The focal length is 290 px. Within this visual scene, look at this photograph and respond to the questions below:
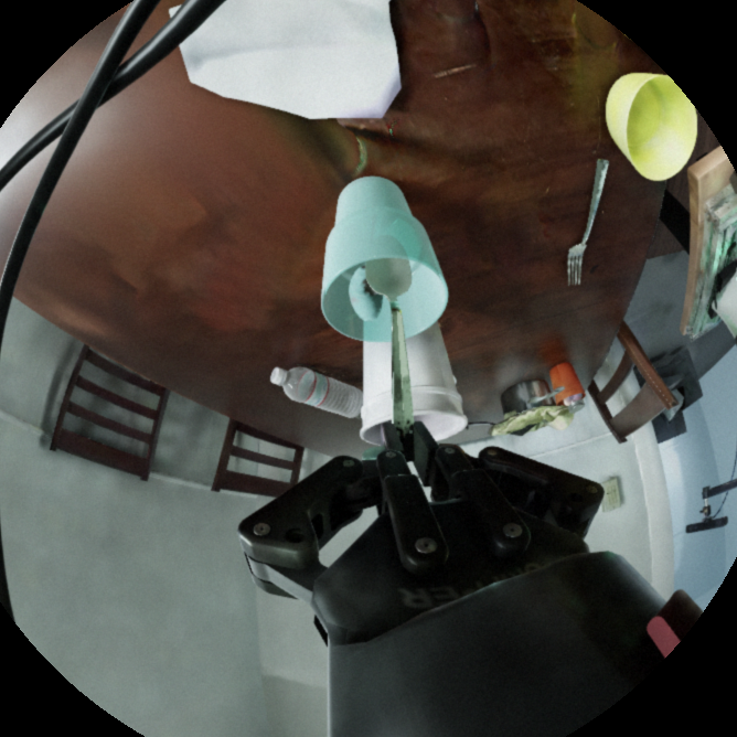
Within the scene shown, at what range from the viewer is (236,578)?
1.110 m

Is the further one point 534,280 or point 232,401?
point 232,401

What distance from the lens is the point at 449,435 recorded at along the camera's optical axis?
0.263 m

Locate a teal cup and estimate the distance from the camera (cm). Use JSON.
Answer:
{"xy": [363, 212], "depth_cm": 18.5}

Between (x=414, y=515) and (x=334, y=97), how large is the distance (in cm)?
27.0

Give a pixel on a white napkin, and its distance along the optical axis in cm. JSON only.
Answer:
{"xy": [317, 65], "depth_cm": 13.6}

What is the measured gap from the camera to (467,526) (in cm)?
7.7

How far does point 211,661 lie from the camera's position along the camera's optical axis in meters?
0.729

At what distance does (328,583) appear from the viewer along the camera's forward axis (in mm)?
57

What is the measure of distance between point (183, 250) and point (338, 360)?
315 mm

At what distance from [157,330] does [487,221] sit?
50.9 centimetres

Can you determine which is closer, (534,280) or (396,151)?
(396,151)

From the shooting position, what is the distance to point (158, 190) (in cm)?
20.5

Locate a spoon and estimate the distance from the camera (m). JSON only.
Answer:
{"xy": [378, 271], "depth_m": 0.208}

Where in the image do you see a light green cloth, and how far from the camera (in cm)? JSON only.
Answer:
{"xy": [562, 420], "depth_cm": 61.4}

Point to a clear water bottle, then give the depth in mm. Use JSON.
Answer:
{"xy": [320, 391], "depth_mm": 518}

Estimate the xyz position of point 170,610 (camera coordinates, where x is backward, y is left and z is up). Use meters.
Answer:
(-0.720, 0.803, -1.014)

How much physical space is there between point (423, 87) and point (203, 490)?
1509 mm

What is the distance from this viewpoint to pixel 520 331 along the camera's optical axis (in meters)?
0.468

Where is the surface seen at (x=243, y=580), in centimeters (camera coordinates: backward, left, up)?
(-113.9, 62.8, -109.7)

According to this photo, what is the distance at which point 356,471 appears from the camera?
10.8 centimetres

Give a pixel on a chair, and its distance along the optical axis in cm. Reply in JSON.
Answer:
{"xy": [119, 463], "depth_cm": 75.9}

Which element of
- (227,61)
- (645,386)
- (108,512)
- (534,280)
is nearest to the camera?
(227,61)
